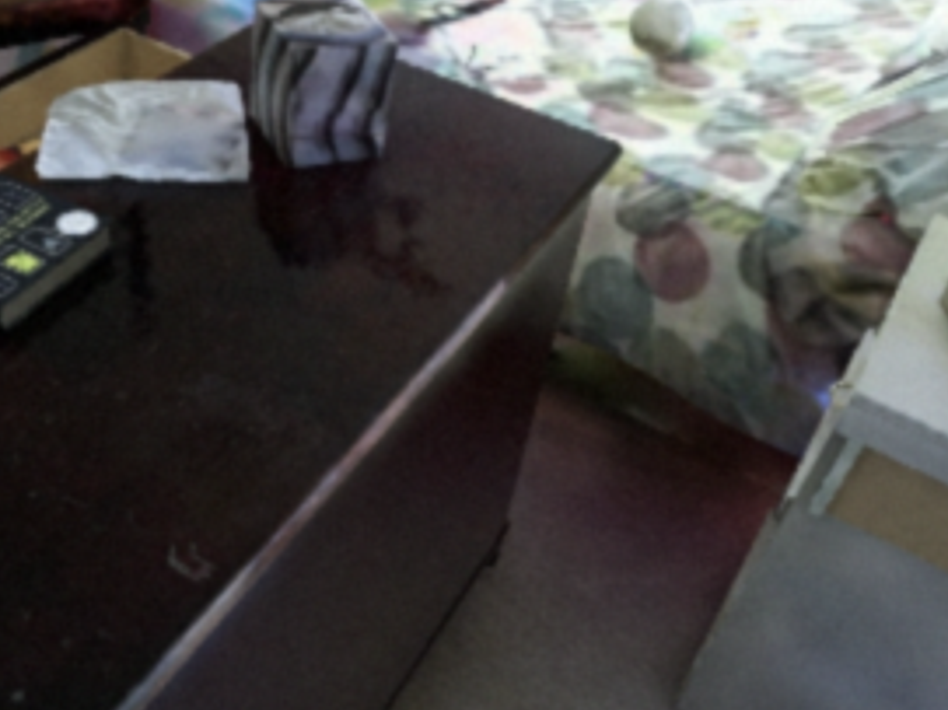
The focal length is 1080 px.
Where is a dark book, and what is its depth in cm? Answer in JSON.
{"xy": [5, 246], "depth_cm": 94.0}
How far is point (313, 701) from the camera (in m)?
1.113
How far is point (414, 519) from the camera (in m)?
1.170
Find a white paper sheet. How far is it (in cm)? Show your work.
Location: (152, 141)
Edge pixels: (45, 131), (244, 131)
Size in pixels = 244 - 45 = 199 px
Real size ≈ 20.4 cm
Depth = focal length * real size / size in pixels = 1080 * 20.4 / 199 = 110.7 cm
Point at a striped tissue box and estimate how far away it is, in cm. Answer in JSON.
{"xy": [334, 47], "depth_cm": 105.1}
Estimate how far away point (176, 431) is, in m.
0.850
